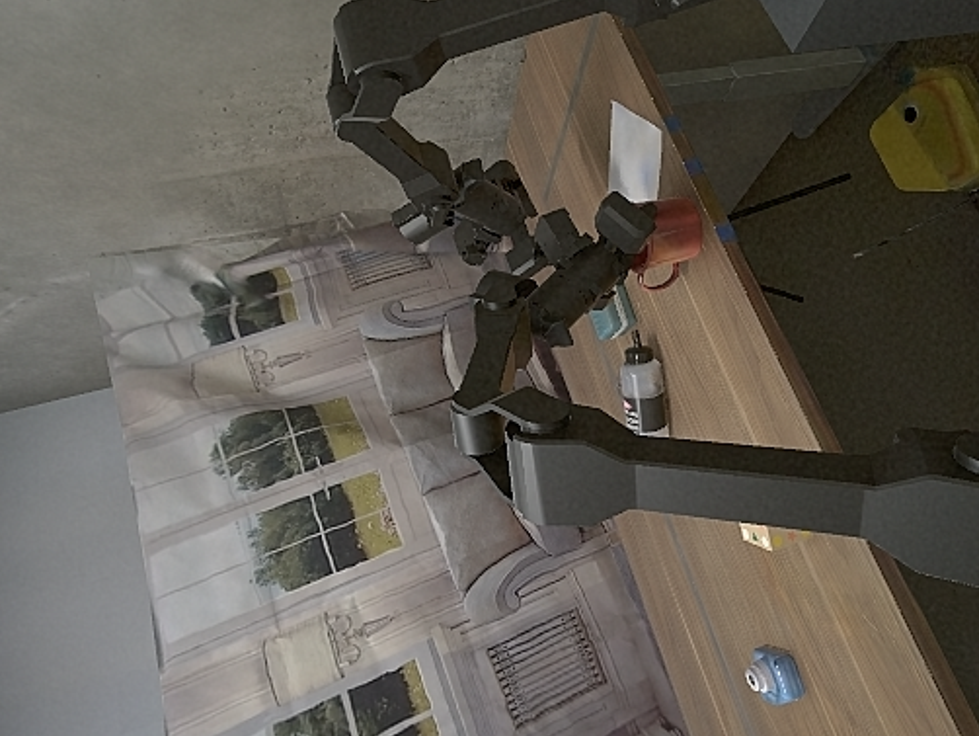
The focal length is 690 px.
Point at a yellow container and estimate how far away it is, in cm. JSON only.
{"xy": [940, 104], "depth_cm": 140.4}
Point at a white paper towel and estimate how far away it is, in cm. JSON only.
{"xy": [626, 161], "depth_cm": 101.6}
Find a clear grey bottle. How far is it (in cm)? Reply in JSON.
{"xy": [646, 403], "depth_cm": 102.9}
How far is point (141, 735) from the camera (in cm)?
170.6
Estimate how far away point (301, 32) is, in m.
1.155
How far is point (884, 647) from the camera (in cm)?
69.8
